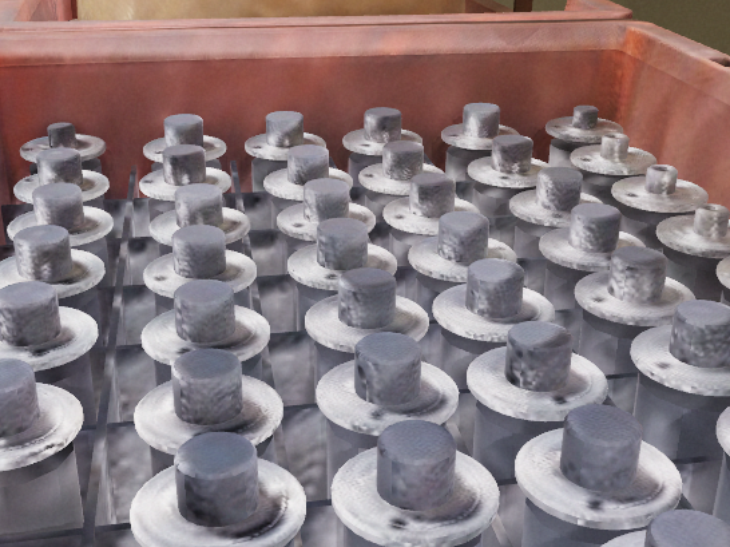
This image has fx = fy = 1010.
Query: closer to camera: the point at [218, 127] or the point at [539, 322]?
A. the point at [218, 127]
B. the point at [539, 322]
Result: B
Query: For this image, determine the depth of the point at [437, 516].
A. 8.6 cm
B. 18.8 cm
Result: B
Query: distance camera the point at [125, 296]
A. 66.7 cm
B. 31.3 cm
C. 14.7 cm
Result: B
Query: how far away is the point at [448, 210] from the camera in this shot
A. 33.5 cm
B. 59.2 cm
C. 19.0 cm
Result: A
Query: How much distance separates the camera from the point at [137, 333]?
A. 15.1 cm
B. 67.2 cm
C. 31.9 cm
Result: C
